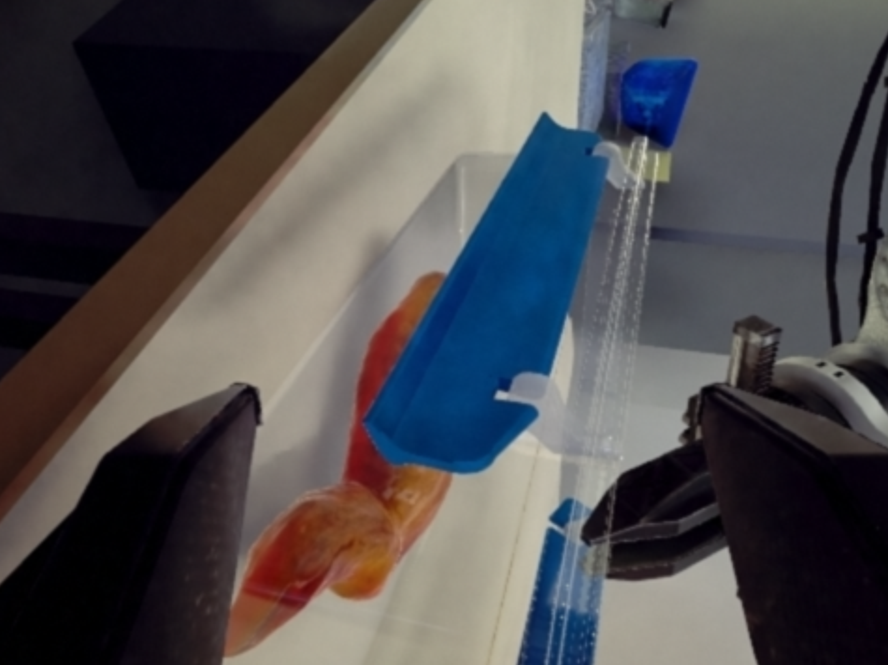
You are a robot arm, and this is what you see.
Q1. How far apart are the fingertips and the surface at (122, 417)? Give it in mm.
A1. 46 mm

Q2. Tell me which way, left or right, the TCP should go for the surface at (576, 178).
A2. Right

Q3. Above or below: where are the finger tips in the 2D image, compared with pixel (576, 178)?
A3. Below

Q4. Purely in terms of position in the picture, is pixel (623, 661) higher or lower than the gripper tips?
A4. Lower

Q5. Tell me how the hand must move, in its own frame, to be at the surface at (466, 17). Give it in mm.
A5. Right 6 mm / up 16 mm / forward 189 mm

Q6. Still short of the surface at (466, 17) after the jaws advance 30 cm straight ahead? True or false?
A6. False

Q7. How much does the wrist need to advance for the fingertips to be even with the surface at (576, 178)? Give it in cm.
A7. 11.0 cm

